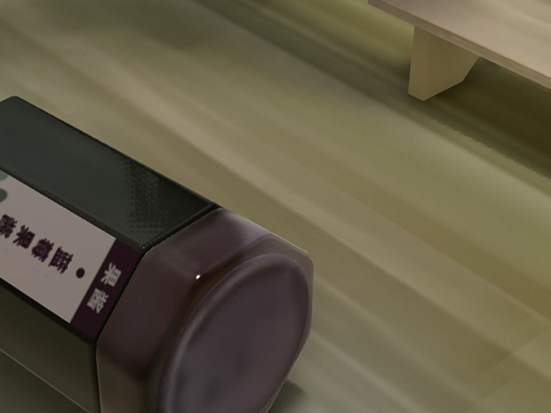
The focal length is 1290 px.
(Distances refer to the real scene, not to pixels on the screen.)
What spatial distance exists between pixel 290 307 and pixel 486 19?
199 mm

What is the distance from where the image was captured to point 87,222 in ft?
1.180

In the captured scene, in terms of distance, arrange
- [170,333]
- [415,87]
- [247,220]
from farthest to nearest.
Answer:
[415,87]
[247,220]
[170,333]

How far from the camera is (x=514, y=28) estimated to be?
51.9cm

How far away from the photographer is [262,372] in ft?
1.249

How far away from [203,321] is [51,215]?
2.23 inches

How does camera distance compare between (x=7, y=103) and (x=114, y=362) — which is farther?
(x=7, y=103)

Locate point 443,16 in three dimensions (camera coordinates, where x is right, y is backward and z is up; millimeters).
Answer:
(69, -526, 77)

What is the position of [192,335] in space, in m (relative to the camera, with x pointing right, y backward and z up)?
(-0.022, -0.344, -0.034)

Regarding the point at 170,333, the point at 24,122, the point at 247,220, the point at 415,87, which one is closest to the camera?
the point at 170,333

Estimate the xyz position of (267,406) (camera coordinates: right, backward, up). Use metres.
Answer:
(-0.003, -0.393, -0.061)

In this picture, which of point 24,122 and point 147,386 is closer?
point 147,386

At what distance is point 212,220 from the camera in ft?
1.179

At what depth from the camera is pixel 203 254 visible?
13.65 inches

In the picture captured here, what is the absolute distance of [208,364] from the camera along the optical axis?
14.01 inches

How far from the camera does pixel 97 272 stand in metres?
0.353

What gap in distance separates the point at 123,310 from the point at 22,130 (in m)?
0.081

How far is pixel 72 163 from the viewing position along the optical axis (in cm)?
38.2

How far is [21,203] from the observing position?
0.373m

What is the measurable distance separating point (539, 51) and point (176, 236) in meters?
0.210

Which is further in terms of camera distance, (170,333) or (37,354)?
(37,354)

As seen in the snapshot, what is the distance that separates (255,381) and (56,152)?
9.1cm
